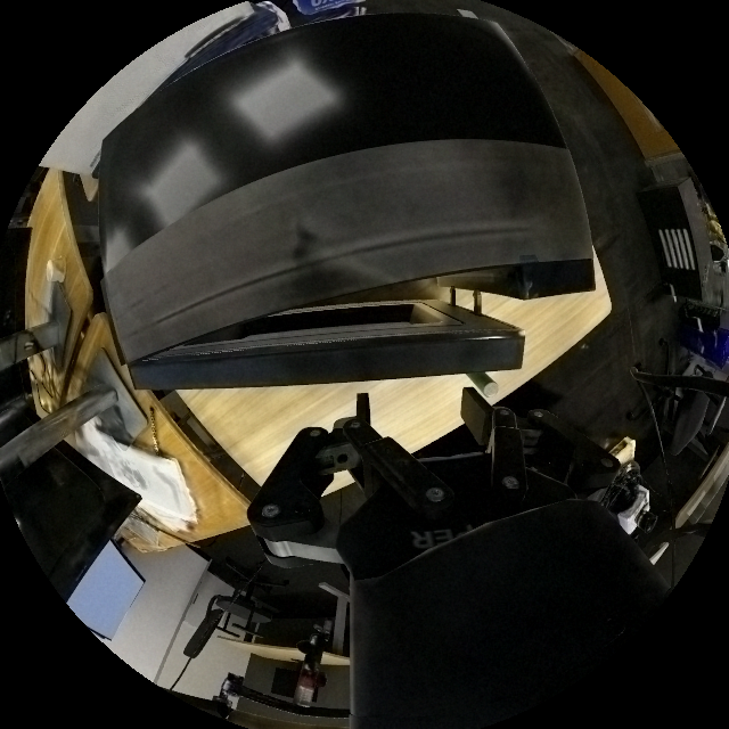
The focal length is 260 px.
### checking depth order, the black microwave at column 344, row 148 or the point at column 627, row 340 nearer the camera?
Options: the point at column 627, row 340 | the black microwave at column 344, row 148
the black microwave at column 344, row 148

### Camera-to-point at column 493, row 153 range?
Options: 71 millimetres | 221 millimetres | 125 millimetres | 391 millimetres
125 millimetres

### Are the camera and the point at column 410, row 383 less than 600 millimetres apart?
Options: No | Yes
Yes

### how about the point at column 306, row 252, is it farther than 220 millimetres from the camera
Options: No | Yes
No

